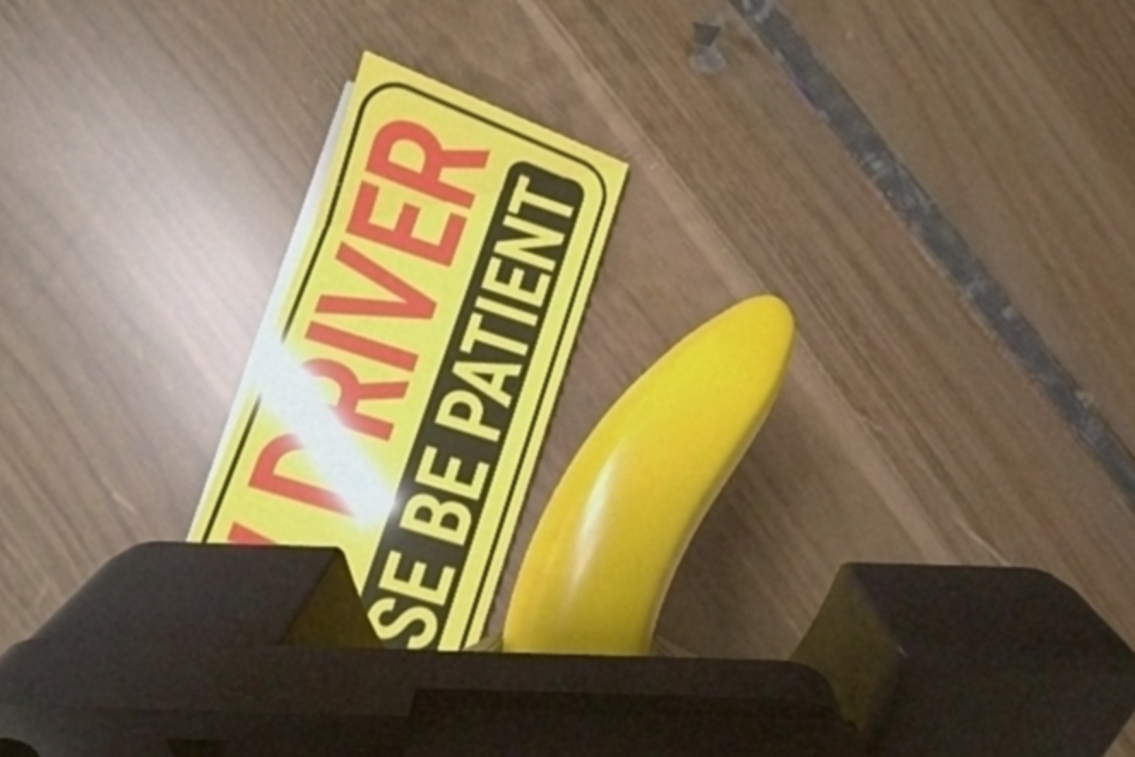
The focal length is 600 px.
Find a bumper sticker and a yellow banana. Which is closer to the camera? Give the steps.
Bumper sticker: at (447, 293), depth ≈ 21.6 cm
Yellow banana: at (613, 497), depth ≈ 13.1 cm
Depths: 13.1 < 21.6
Answer: yellow banana
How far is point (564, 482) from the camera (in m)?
0.14
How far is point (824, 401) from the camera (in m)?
0.23
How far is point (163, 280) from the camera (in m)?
0.21
